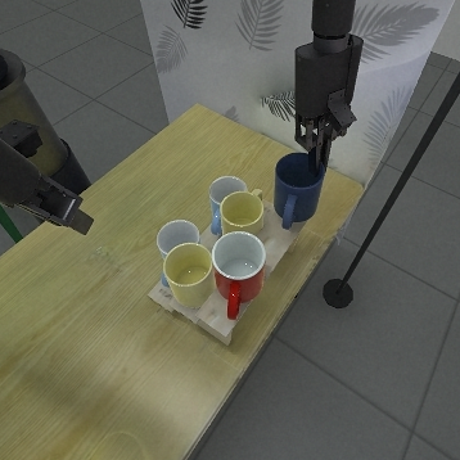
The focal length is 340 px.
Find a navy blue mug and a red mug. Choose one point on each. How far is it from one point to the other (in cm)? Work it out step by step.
Navy blue mug: pixel (291, 181), depth ≈ 62.4 cm
Red mug: pixel (238, 288), depth ≈ 48.4 cm
Gap across the image ≈ 18.8 cm
Depth gap = 62.4 - 48.4 = 14.0 cm
Distance = √(gap across the image² + depth gap²) = √(18.8² + 14.0²) = 23.4 cm
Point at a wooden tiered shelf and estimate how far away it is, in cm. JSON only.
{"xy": [215, 306], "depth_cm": 55.0}
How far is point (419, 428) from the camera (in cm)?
124.3
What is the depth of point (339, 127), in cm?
45.4
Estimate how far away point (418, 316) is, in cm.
148.1
